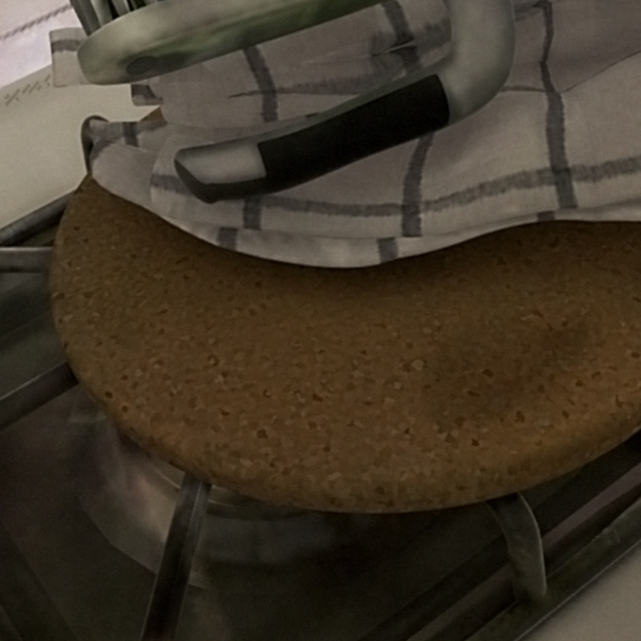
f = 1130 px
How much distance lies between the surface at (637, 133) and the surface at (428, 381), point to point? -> 76 millimeters
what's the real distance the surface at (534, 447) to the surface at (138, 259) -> 118 millimeters
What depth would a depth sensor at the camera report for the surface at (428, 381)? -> 262 millimeters
